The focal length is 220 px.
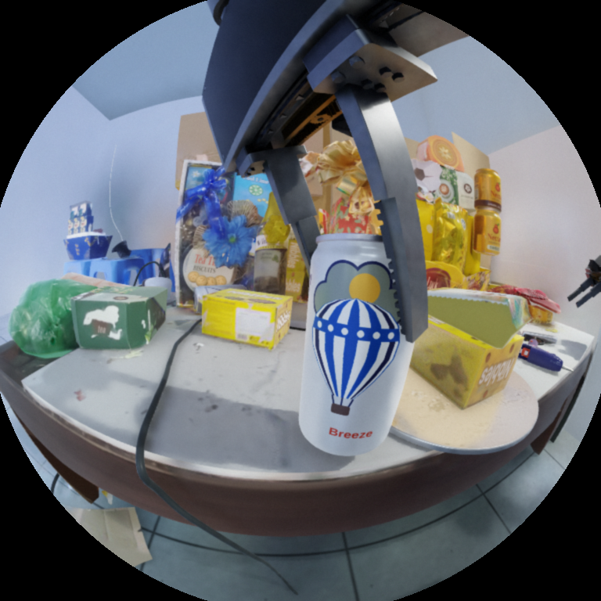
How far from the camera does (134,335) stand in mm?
217

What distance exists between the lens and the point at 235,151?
101 millimetres

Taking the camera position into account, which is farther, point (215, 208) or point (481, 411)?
point (215, 208)

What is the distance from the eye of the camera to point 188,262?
453 mm

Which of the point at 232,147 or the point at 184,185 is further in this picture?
the point at 184,185

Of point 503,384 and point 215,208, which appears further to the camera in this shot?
point 215,208

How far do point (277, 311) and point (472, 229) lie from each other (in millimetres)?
452

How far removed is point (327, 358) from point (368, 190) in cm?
35.3

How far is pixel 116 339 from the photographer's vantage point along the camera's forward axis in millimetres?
200

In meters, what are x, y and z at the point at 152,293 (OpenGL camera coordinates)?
(-0.223, 0.010, -0.274)

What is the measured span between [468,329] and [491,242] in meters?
0.31

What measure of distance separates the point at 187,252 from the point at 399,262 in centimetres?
49.9

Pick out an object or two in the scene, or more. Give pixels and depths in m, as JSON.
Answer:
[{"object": "round silver plate", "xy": [419, 414], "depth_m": 0.137}, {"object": "yellow snack box", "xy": [241, 322], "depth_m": 0.277}, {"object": "white drink can", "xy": [340, 333], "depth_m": 0.085}, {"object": "blue hot glue gun", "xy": [527, 354], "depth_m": 0.210}, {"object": "green box", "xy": [104, 310], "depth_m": 0.187}]

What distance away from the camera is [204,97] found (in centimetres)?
10.0

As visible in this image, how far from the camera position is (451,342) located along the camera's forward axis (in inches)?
6.20

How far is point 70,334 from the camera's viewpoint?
0.19 m

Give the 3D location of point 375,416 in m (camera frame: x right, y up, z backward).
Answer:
(0.035, -0.055, -0.088)

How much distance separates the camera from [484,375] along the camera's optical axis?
0.414 ft
